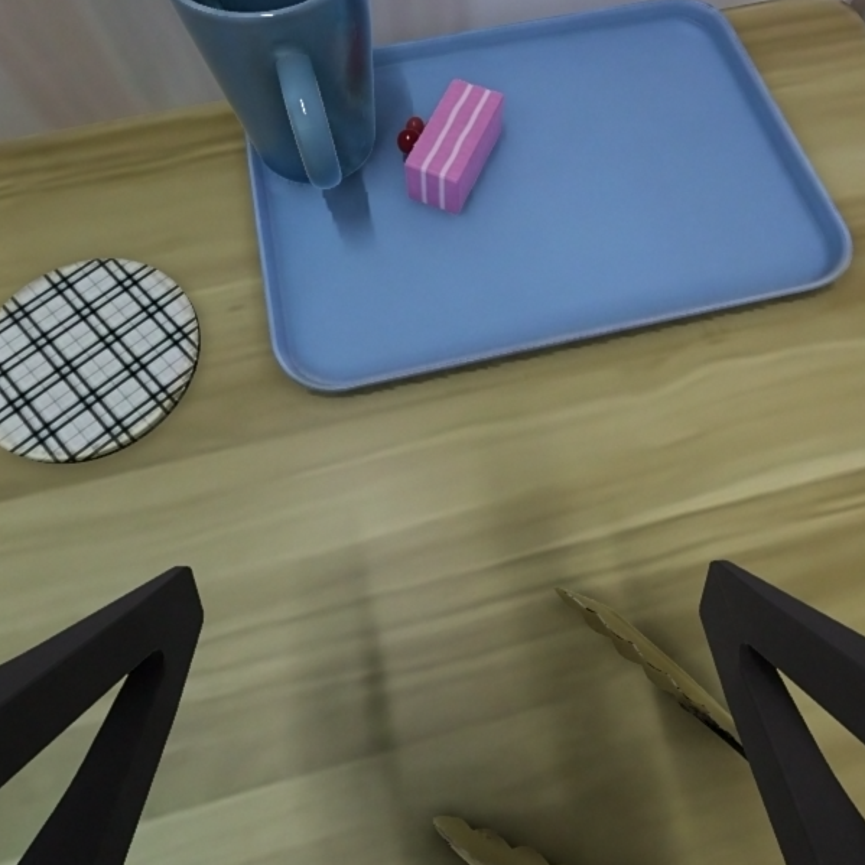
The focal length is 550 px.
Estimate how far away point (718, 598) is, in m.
0.103
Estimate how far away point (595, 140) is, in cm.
31.7
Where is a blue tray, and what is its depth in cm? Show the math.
Pixel: (597, 110)
Endpoints: (258, 240), (788, 125)
Size in the image = sqrt((788 - 258)^2 + (240 - 125)^2) = 542 px
True size ≈ 30.5 cm
Distance from the camera = focal length * true size / size in the image = 550 * 30.5 / 542 = 31.0 cm
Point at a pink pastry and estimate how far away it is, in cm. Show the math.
Pixel: (439, 158)
Endpoints: (414, 200), (474, 85)
Size in the image = sqrt((474 - 414)^2 + (200 - 85)^2) = 130 px
True size ≈ 6.9 cm
Distance from the camera = focal length * true size / size in the image = 550 * 6.9 / 130 = 29.2 cm
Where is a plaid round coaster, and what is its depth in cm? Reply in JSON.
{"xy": [77, 403], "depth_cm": 26.0}
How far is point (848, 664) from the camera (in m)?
0.070
